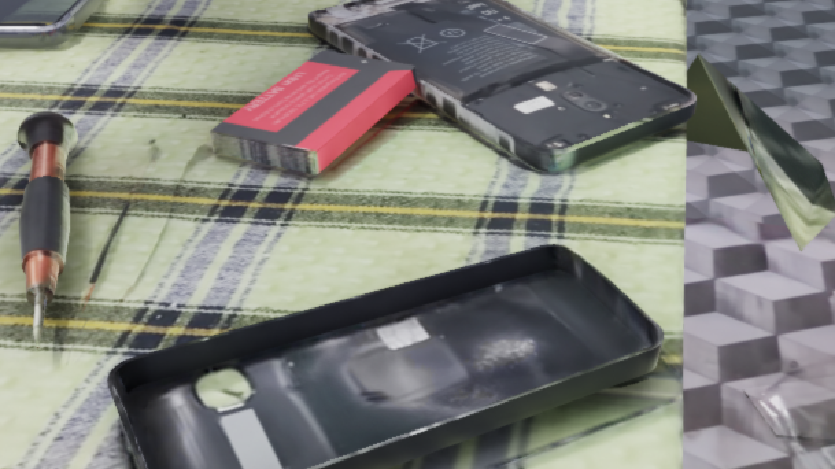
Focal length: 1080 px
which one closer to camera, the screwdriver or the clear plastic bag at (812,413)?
The screwdriver.

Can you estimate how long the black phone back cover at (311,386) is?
12.7cm.

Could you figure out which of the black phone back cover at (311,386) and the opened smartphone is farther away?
The opened smartphone.

